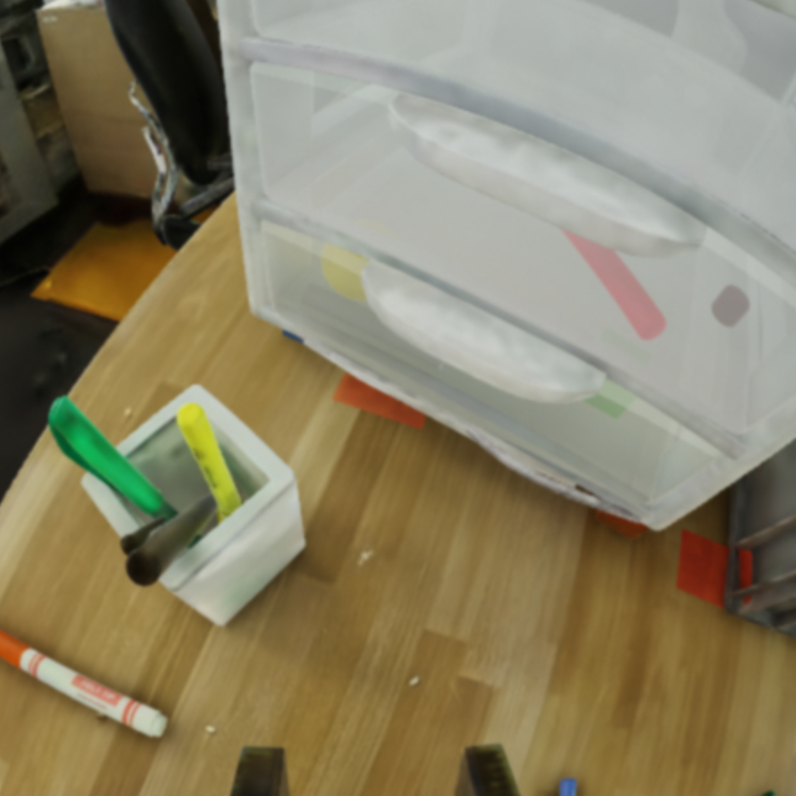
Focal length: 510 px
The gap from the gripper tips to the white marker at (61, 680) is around 22.8 cm.
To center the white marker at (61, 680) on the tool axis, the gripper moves 16.1 cm left and 9.2 cm down.
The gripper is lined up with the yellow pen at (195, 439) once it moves 5.3 cm left and 4.6 cm up.
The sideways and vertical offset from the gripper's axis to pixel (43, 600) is 18.9 cm left and 6.5 cm down.
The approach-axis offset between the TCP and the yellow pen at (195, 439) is 9.0 cm.
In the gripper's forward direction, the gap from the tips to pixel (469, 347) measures 12.8 cm.
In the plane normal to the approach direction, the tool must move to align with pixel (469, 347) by 4.1 cm right and 7.4 cm up.
